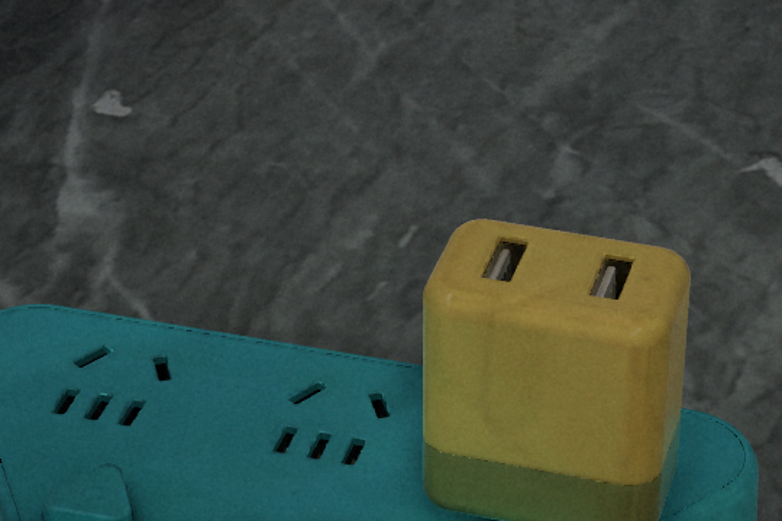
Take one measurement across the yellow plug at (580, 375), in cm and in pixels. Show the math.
Real span ~ 4.3 cm
Opposite edges: (423, 364), (683, 383)
Span in the image = sqrt((683 - 423)**2 + (383 - 364)**2) = 261 px
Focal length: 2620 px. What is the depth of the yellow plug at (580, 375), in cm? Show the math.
Distance = focal length * real span / span in the image = 2620 * 4.3 / 261 = 43.2 cm
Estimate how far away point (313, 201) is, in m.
0.56
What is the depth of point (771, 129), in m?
0.57
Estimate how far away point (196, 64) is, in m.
0.60
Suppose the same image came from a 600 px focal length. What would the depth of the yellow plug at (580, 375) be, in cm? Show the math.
Distance = focal length * real span / span in the image = 600 * 4.3 / 261 = 9.9 cm
